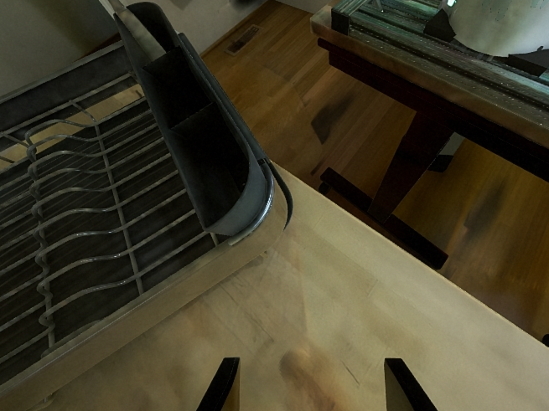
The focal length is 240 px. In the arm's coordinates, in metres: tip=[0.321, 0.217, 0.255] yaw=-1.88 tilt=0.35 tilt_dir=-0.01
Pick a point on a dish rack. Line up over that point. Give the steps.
Dish rack: at (105, 333)
Where the gripper would land: (321, 323)
Offset right in the picture ≈ -0.150 m
Offset up in the picture ≈ 0.004 m
Picture right, in the arm's axes = (cos(yaw), sin(yaw)) = (cos(-1.88), sin(-1.88)) = (-0.304, -0.953)
Picture up, in the arm's axes = (-sin(yaw), cos(yaw)) = (0.953, -0.304)
Move = offset right × picture right + offset up × picture up = -0.150 × (-0.304, -0.953) + 0.004 × (0.953, -0.304) = (0.049, 0.142) m
Target = tip + move = (0.321, 0.217) + (0.049, 0.142) = (0.370, 0.359) m
Distance to move = √(0.049² + 0.142²) = 0.150 m
Lined up already (within 0.02 m)? 0.150 ≥ 0.02, so no
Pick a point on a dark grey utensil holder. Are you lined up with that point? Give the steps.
Dark grey utensil holder: at (220, 141)
Where the gripper would land: (321, 323)
Offset right in the picture ≈ -0.094 m
Offset up in the picture ≈ 0.169 m
Picture right, in the arm's axes = (cos(yaw), sin(yaw)) = (cos(-1.88), sin(-1.88)) = (-0.304, -0.953)
Picture up, in the arm's axes = (-sin(yaw), cos(yaw)) = (0.953, -0.304)
Move = offset right × picture right + offset up × picture up = -0.094 × (-0.304, -0.953) + 0.169 × (0.953, -0.304) = (0.190, 0.038) m
Target = tip + move = (0.321, 0.217) + (0.190, 0.038) = (0.511, 0.255) m
Distance to move = √(0.190² + 0.038²) = 0.194 m
Lined up (within 0.02 m)? 0.194 ≥ 0.02, so no
